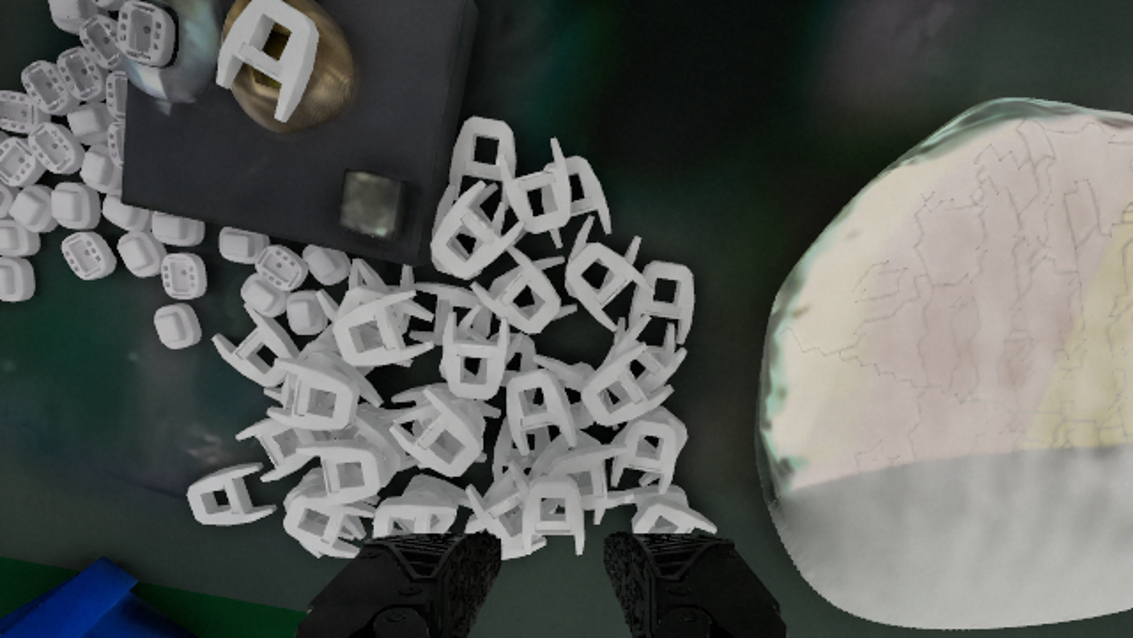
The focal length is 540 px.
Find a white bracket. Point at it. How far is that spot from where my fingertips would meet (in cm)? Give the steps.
Where the fingertips would meet: pixel (553, 537), depth ~ 18.7 cm
White bracket: pixel (576, 520), depth ~ 19.3 cm
Forward = object depth - fingertip depth = 19.3 - 18.7 = 0.6 cm
Right of the fingertips ~ 0.8 cm
Down from the fingertips ~ -0.3 cm
Straight-line distance = sqrt(forward**2 + right**2 + down**2) = sqrt(0.6**2 + 0.8**2 + (-0.3)**2) = 1.0 cm
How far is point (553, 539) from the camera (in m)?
0.23
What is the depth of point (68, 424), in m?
0.22
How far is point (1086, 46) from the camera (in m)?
0.19
